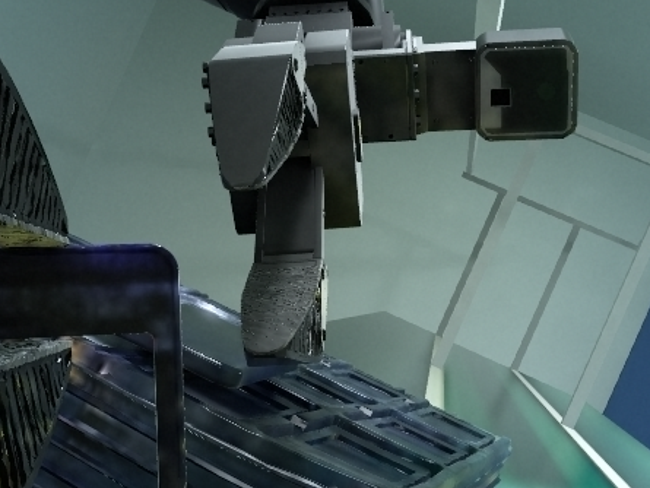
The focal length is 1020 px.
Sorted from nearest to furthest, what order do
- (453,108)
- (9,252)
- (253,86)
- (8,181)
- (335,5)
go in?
1. (8,181)
2. (9,252)
3. (253,86)
4. (453,108)
5. (335,5)

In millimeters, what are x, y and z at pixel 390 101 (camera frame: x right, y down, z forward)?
(31, -66, 474)

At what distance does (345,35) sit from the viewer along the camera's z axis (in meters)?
0.425

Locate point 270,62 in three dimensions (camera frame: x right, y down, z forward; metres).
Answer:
(-0.017, -0.057, 0.322)

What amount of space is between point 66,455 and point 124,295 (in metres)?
0.229

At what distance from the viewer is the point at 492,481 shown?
0.707m

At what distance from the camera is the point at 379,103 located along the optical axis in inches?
18.68

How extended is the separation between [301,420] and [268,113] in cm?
20.3

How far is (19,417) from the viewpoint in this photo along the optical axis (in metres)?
0.165

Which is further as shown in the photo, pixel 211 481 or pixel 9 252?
pixel 211 481

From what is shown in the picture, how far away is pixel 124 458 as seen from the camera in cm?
40.6

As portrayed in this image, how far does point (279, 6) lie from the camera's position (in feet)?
1.793

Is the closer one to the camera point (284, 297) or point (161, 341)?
point (161, 341)

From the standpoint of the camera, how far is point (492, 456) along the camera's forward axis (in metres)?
0.648

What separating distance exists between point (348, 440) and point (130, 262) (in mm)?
305

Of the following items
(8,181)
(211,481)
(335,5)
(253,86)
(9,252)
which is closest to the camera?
(8,181)

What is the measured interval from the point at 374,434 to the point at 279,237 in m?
0.159

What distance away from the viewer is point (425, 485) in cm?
42.9

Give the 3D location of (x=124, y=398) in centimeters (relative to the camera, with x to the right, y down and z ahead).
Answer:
(-8.1, 6.2, 41.1)

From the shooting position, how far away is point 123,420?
40.6cm

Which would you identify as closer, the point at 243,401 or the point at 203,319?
the point at 243,401

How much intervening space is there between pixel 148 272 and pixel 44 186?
3.3cm

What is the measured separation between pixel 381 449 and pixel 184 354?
120 millimetres
